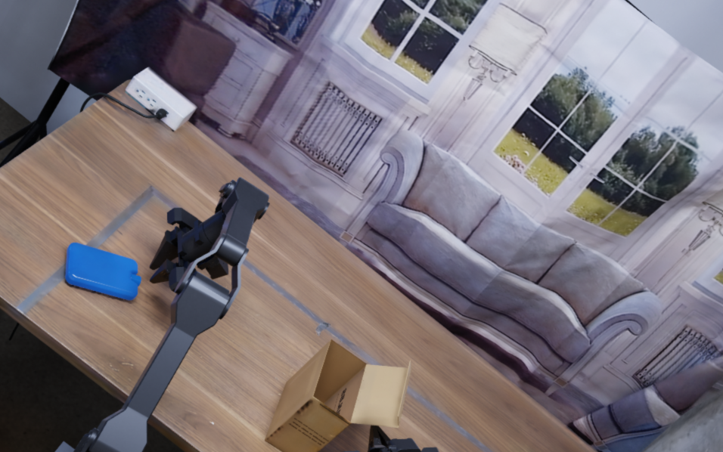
Query: What depth does the camera see the cardboard box at column 355, row 388 at (cm)? Leave out the unit.
Result: 184
Query: I want to know how far the cardboard box at column 355, row 388 is from the point at column 48, row 415. Report lengths in cm. Leave out the unit.
Result: 113
Query: Depth comparison between the point at column 132, row 338 and the point at column 48, row 415: which is farther?
Result: point at column 48, row 415
